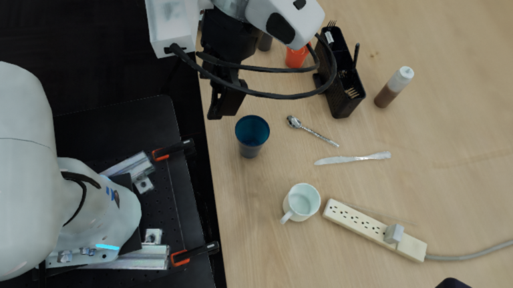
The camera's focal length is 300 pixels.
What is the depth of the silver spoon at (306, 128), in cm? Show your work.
True size ~ 16.9 cm
Edge pixels: (286, 118), (339, 144)
Size in pixels = sqrt((339 - 286)**2 + (144 - 118)**2) = 59 px
Distance from the camera = focal length * true size / size in pixels = 300 * 16.9 / 59 = 85.9 cm
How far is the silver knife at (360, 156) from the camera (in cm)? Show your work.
True size ~ 22.3 cm
Edge pixels: (316, 161), (390, 154)
Size in pixels = sqrt((390 - 316)**2 + (161 - 154)**2) = 74 px
Distance from the camera = focal length * true size / size in pixels = 300 * 22.3 / 74 = 90.4 cm
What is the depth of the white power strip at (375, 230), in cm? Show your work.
True size ~ 26.4 cm
Edge pixels: (326, 206), (425, 255)
Size in pixels = sqrt((425 - 326)**2 + (255 - 206)**2) = 110 px
Distance from the camera = focal length * true size / size in pixels = 300 * 26.4 / 110 = 72.0 cm
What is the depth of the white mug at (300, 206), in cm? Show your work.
True size ~ 9.4 cm
Edge pixels: (300, 183), (300, 221)
Size in pixels = 221 - 183 = 38 px
Distance from the camera = focal length * true size / size in pixels = 300 * 9.4 / 38 = 74.2 cm
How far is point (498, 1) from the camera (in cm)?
119.4
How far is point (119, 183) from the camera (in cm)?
67.3
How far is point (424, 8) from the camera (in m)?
1.144
